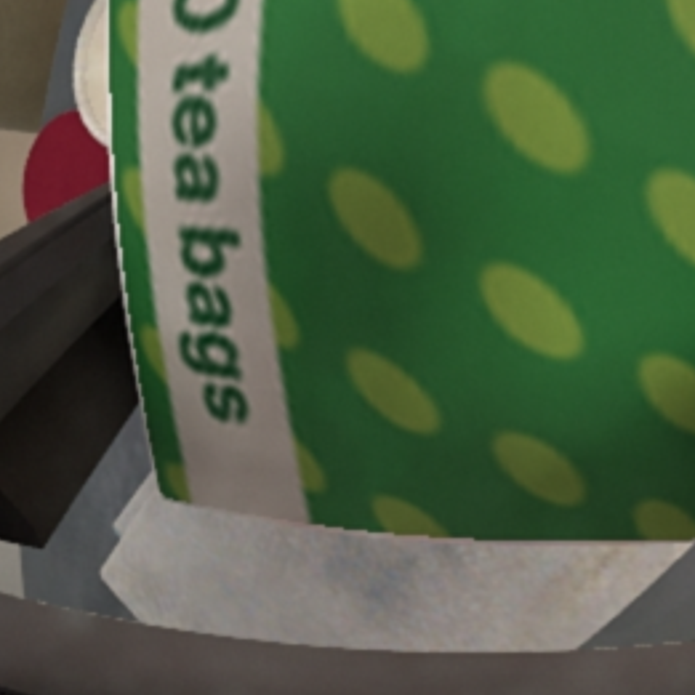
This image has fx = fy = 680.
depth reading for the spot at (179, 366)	7.7 cm
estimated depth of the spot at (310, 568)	23.3 cm
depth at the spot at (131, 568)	27.3 cm
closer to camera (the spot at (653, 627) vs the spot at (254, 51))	The spot at (254, 51)
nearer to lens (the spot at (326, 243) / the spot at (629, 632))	The spot at (326, 243)
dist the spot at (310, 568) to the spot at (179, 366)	17.4 cm
